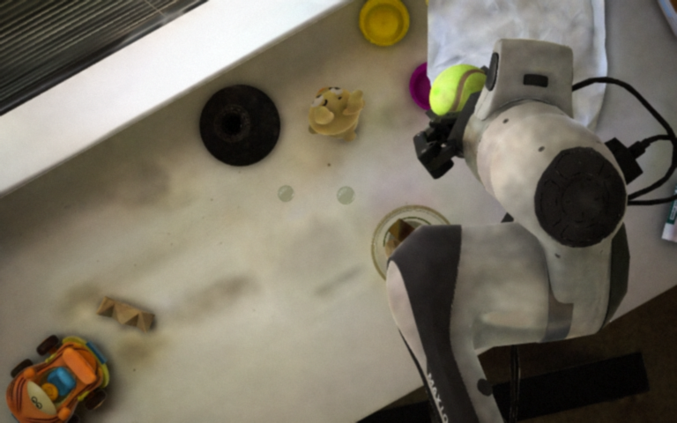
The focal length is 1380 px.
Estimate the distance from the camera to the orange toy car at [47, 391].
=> 5.3 feet
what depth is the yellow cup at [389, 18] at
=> 5.4 feet
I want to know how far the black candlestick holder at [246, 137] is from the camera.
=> 5.3 feet
